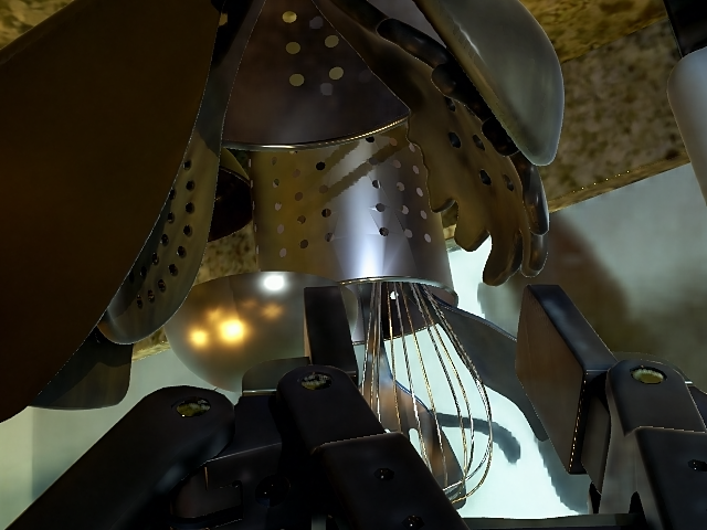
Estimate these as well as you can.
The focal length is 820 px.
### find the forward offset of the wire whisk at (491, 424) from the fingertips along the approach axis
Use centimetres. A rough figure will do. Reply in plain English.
Depth-wise, along the approach, the wire whisk at (491, 424) lies in front of the fingers by 23 cm.

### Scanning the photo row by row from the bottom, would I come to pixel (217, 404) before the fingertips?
Yes.

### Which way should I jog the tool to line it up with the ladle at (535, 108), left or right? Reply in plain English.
Horizontally, the ladle at (535, 108) is offset from the gripper to the right.

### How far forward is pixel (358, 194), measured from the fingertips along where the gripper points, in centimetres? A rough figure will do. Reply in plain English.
The axial distance from the jaws to pixel (358, 194) is 29 cm.

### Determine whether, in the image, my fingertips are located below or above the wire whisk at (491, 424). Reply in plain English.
In the image, the fingertips are above the wire whisk at (491, 424).

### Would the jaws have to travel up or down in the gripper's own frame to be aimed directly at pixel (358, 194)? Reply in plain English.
In the gripper's own frame, pointing straight at pixel (358, 194) requires the gripper to move down.

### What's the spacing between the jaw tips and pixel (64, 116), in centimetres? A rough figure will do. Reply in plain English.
Right now, pixel (64, 116) is 9 cm from the gripper tips.

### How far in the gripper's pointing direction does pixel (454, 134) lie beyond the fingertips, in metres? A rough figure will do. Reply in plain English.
The approach depth from the fingertips to pixel (454, 134) is about 0.12 m.

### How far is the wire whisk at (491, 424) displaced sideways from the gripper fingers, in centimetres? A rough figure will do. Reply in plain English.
In the left-right direction, the wire whisk at (491, 424) is displaced from the claw by 8 cm to the right.

